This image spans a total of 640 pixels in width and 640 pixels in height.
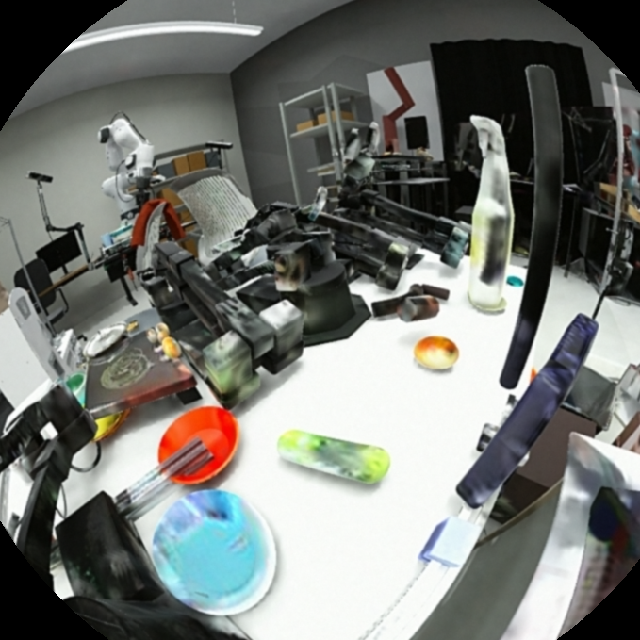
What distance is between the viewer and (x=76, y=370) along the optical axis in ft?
3.374

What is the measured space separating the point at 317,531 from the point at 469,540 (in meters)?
0.108

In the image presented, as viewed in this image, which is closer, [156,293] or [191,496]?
[191,496]

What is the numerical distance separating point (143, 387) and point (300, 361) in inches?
7.72

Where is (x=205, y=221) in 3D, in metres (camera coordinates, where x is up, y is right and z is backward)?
(0.438, -0.517, -1.060)

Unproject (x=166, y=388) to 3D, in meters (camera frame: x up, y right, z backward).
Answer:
(-0.074, -0.170, -0.253)

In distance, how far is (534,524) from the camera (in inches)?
6.85

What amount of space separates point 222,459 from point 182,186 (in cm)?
109.0

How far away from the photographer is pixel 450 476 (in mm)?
167

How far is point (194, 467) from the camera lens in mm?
202

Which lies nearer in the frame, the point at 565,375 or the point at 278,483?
the point at 565,375

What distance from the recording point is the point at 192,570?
0.121 meters

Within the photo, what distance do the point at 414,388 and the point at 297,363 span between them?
145 millimetres

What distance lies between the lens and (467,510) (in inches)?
4.91

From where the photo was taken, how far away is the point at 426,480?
17.1 centimetres

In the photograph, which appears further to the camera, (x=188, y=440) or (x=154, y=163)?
(x=154, y=163)

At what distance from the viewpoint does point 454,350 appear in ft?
0.829
